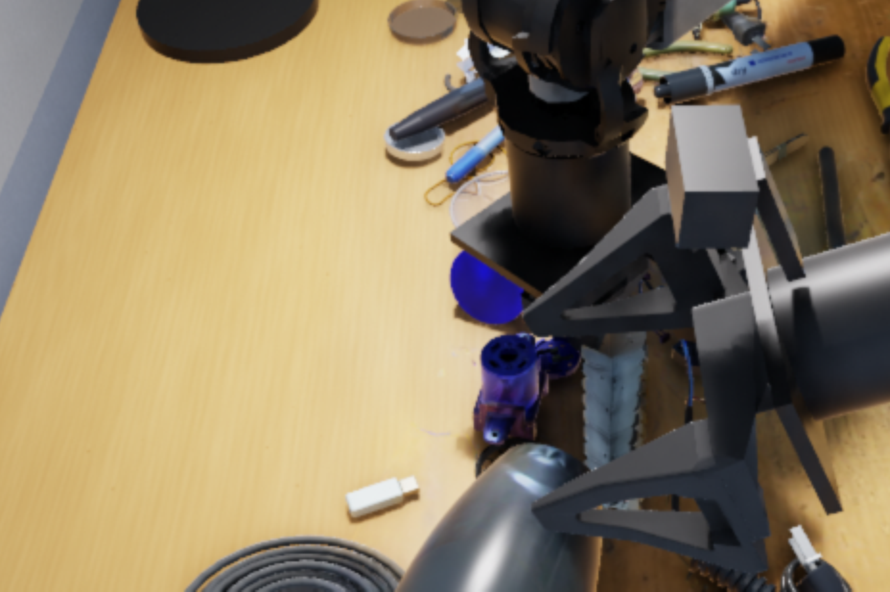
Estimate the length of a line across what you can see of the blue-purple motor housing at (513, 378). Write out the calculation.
Physical size ≈ 5.5 cm
Endpoints: (505, 440), (519, 333)
Apparent size = √((519 - 505)² + (440 - 333)²) = 108 px
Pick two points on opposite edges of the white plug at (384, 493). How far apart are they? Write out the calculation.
Physical size ≈ 3.6 cm
Endpoints: (349, 505), (417, 483)
Apparent size = √((417 - 349)² + (505 - 483)²) = 71 px
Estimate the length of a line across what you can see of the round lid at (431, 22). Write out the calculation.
Physical size ≈ 5.1 cm
Endpoints: (387, 22), (456, 22)
Apparent size = 456 - 387 = 69 px
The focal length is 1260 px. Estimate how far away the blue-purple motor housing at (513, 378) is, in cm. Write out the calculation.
Depth = focal length · physical size / apparent size = 1260 · 5.5 / 108 = 64.2 cm
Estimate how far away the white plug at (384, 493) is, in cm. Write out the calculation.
Depth = focal length · physical size / apparent size = 1260 · 3.6 / 71 = 63.9 cm
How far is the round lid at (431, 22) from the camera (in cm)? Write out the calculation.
Depth = focal length · physical size / apparent size = 1260 · 5.1 / 69 = 93.1 cm
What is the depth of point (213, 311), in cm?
74.5
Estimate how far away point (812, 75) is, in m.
0.851
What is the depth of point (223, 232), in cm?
79.4
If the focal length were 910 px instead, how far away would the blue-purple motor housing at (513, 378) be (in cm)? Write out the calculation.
Depth = focal length · physical size / apparent size = 910 · 5.5 / 108 = 46.3 cm
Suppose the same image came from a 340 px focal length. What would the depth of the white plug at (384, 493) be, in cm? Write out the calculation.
Depth = focal length · physical size / apparent size = 340 · 3.6 / 71 = 17.2 cm
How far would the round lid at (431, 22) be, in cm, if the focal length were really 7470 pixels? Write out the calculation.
Depth = focal length · physical size / apparent size = 7470 · 5.1 / 69 = 552.1 cm
